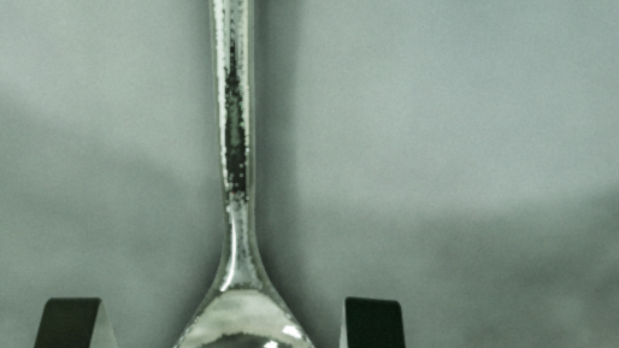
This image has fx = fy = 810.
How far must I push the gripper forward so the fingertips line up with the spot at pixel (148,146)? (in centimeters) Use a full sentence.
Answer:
For the fingertips to be even with the spot at pixel (148,146), the arm must advance 2.9 cm.
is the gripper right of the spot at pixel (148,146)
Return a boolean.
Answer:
true
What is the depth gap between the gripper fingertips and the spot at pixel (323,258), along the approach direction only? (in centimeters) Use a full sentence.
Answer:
Looking down the gripper's axis, the fingertips are behind the spot at pixel (323,258) by 2.3 cm.
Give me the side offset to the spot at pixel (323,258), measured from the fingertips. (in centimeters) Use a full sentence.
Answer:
The TCP must translate sideways to align with the spot at pixel (323,258), by 1.4 cm right.
